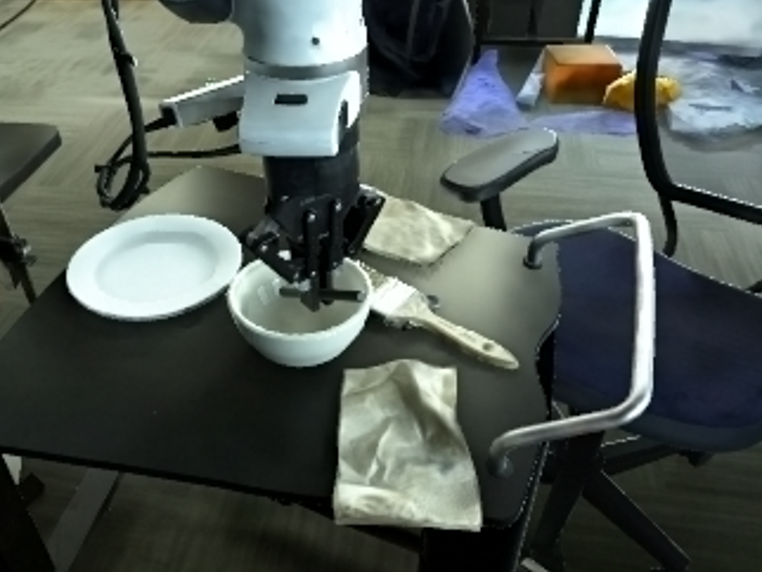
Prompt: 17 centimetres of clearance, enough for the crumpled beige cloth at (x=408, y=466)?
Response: Yes.

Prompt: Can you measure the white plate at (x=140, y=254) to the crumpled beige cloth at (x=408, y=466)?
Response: 41.7 centimetres.

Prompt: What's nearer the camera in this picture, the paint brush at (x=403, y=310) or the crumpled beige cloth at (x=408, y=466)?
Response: The crumpled beige cloth.

